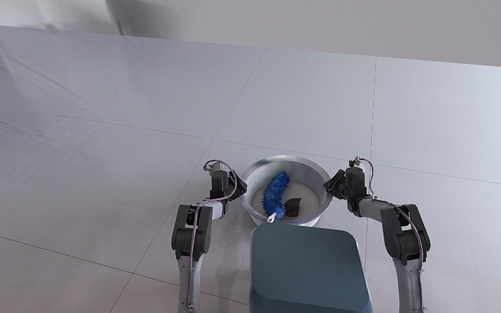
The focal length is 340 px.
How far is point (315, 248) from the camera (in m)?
0.939
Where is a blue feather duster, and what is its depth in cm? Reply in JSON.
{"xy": [277, 209], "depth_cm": 129.2}
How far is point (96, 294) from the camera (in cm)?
118.7
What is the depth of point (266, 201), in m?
1.364
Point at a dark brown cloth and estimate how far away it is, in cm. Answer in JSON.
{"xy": [290, 211], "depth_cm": 138.4}
